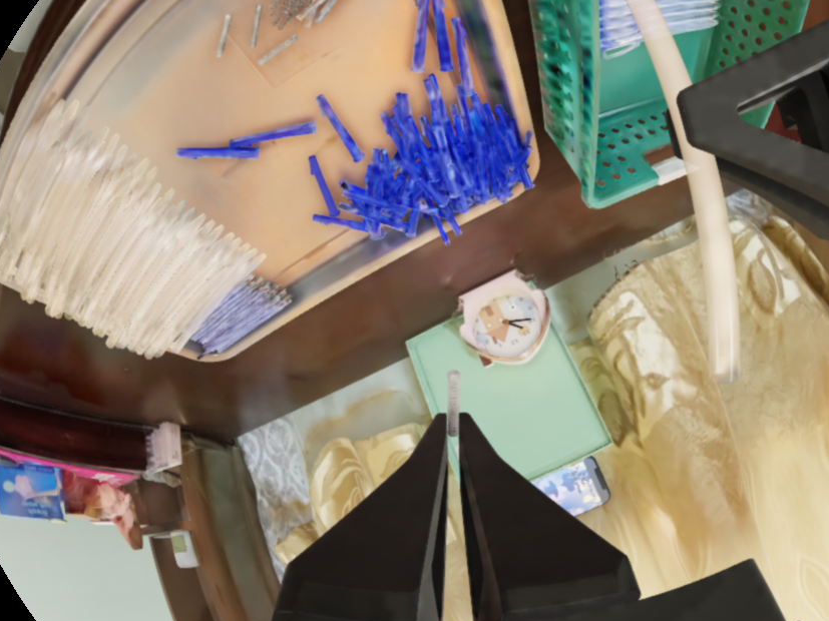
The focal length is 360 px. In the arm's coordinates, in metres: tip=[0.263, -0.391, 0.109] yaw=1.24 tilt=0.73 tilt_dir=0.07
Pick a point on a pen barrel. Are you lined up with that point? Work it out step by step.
Pen barrel: at (152, 273)
Where the gripper would land if lowered straight down: (346, 114)
Gap right in the image ≈ -0.168 m
Gap up in the image ≈ -0.045 m
Image right, in the arm's axes = (cos(yaw), sin(yaw)) = (cos(1.24), sin(1.24)) = (0.325, 0.946)
Image up, in the arm's axes = (-sin(yaw), cos(yaw)) = (-0.946, 0.325)
Move = gap right × image right + gap up × image up = -0.168 × (0.325, 0.946) + (-0.045) × (-0.946, 0.325) = (-0.012, -0.174) m
Target = tip + move = (0.263, -0.391) + (-0.012, -0.174) = (0.251, -0.565) m
Distance to move = √((-0.012)² + (-0.174)²) = 0.174 m
Lined up (within 0.02 m)? 0.174 ≥ 0.02, so no
